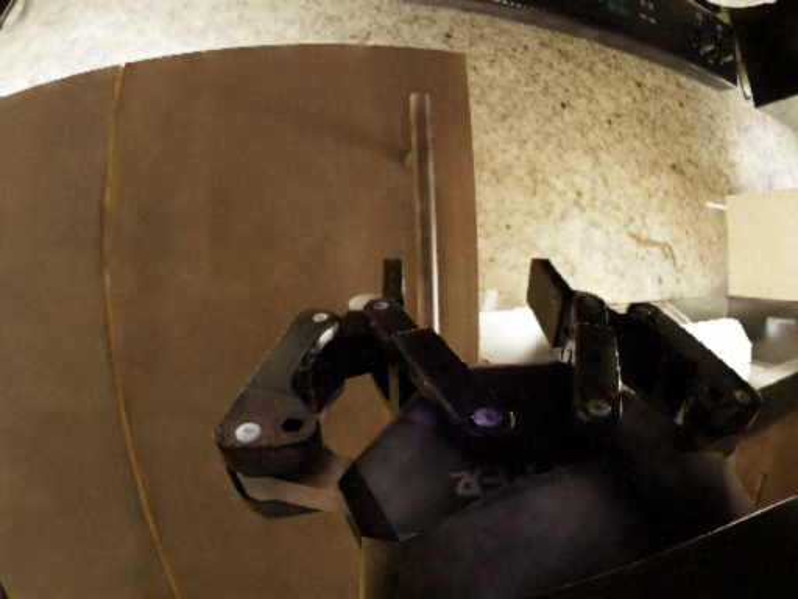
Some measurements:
| vertical aim offset for the surface at <317, 91>, gripper frame (cm; use signs: + is down) | -7.9 |
| vertical aim offset for the surface at <41, 379>, gripper frame (cm; positive means down) | +7.9 |
| side offset from the gripper to the surface at <317, 91> (cm; positive means right) | -8.1 |
| the surface at <480, 187> side relative to gripper (left/right) | right |
